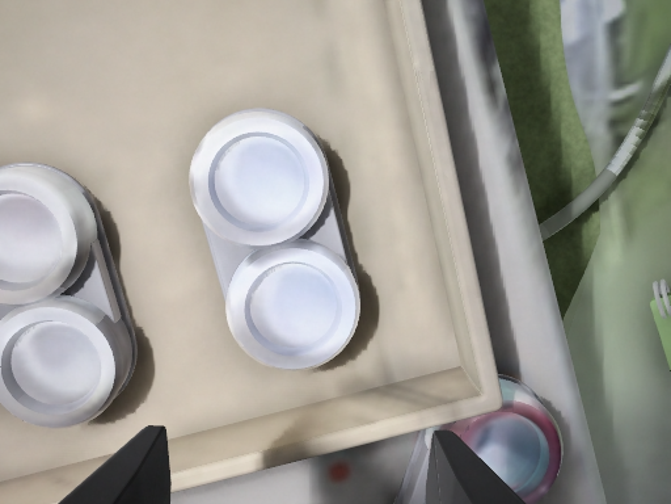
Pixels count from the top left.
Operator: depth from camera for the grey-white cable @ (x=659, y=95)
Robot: About 10.9 inches.
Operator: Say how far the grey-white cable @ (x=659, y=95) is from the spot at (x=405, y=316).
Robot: They're about 6.7 inches apart.
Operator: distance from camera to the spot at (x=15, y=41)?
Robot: 6.0 inches, roughly.
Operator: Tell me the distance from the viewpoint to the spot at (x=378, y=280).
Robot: Close to 6.5 inches.
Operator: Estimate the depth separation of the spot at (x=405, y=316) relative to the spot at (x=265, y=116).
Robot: The spot at (x=405, y=316) is farther by 0.9 inches.
